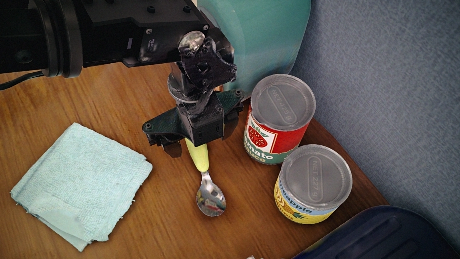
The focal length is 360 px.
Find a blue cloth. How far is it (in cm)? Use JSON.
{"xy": [99, 187], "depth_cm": 38.7}
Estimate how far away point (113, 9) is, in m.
0.202
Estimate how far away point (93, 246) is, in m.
0.363
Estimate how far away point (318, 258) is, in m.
0.321
